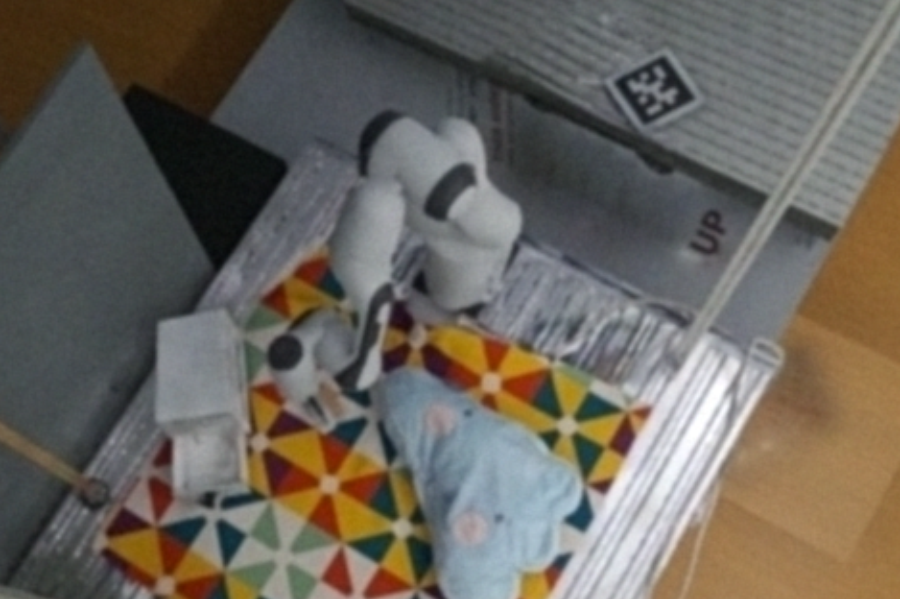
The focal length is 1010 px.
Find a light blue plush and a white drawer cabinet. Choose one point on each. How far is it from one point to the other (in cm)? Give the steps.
Light blue plush: pixel (499, 471), depth ~ 208.0 cm
White drawer cabinet: pixel (183, 386), depth ~ 214.2 cm
Gap across the image ~ 68.4 cm
Depth gap = 214.2 - 208.0 = 6.2 cm
Straight-line distance = sqrt(gap across the image**2 + depth gap**2) = sqrt(68.4**2 + 6.2**2) = 68.7 cm
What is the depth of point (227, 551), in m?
2.24
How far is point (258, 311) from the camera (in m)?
2.38
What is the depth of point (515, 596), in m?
2.08
